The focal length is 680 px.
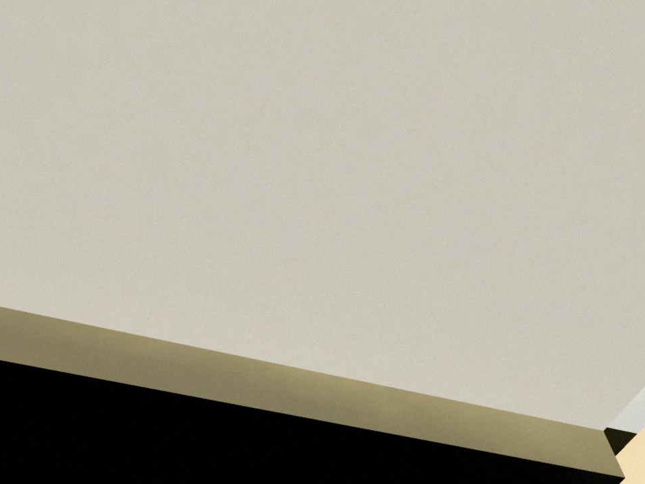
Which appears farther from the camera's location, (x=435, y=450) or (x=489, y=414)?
(x=489, y=414)

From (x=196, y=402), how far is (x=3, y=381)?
198 millimetres

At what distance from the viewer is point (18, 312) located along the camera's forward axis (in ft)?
2.398

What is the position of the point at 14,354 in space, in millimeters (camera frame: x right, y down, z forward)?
(-313, 114, 687)

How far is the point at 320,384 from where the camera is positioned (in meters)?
0.805

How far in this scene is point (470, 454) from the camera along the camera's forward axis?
81.6cm

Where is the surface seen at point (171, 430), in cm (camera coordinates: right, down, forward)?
(-16.8, 21.0, 75.7)

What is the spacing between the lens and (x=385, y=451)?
803 millimetres

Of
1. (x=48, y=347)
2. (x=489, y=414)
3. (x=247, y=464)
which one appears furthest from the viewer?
(x=489, y=414)

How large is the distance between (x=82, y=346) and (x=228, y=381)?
161mm

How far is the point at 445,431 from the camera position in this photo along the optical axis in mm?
817

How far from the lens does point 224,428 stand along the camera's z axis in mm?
760

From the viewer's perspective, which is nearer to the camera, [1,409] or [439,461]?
[1,409]

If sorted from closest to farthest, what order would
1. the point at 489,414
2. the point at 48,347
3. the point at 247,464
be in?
the point at 48,347, the point at 247,464, the point at 489,414

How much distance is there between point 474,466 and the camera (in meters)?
0.832

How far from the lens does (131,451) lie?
775 mm

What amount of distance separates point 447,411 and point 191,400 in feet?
1.052

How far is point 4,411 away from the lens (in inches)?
28.42

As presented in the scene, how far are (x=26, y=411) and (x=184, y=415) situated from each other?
16.7 centimetres

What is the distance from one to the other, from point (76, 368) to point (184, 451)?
167mm

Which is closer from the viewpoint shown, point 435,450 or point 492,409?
point 435,450

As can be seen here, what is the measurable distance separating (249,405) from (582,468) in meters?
0.430

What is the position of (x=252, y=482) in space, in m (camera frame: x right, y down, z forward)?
(-0.085, 0.291, 0.825)
